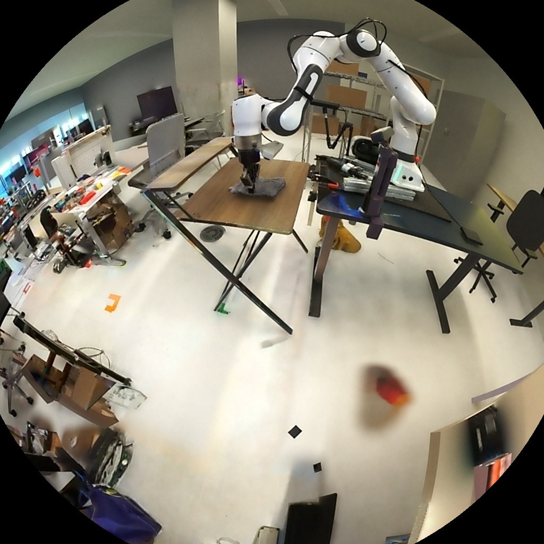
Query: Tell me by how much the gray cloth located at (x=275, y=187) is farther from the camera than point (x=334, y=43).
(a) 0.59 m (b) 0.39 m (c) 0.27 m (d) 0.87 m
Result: b
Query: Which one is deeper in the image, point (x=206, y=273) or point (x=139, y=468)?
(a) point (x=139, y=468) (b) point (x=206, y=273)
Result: b
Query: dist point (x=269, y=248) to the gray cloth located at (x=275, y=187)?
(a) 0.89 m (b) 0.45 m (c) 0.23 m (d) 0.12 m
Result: a
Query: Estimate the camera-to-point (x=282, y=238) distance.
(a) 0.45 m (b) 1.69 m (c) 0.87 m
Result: b
